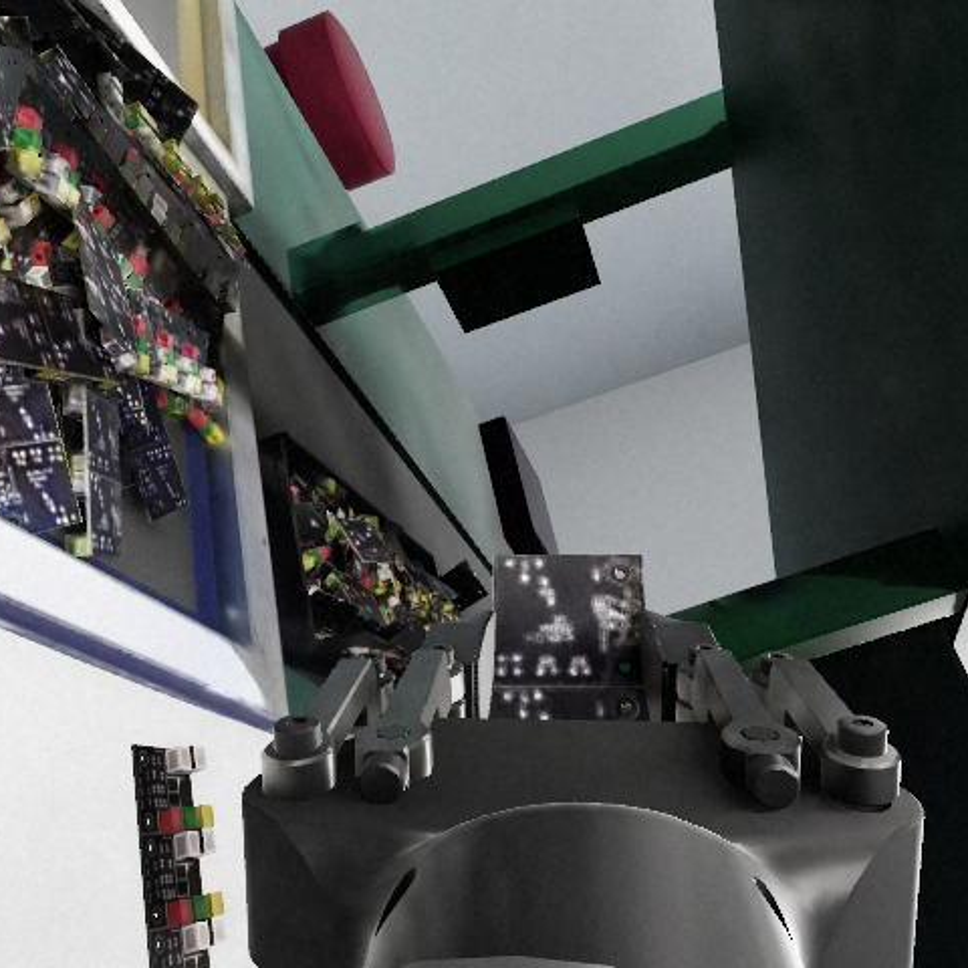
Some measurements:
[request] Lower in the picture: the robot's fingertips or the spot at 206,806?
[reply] The spot at 206,806
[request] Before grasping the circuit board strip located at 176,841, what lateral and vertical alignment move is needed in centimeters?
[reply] Left: 15.8 centimetres, then down: 13.1 centimetres
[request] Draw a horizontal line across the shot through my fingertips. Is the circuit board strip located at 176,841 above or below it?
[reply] Below
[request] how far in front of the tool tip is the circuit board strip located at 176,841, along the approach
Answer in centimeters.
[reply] Approximately 10.9 centimetres
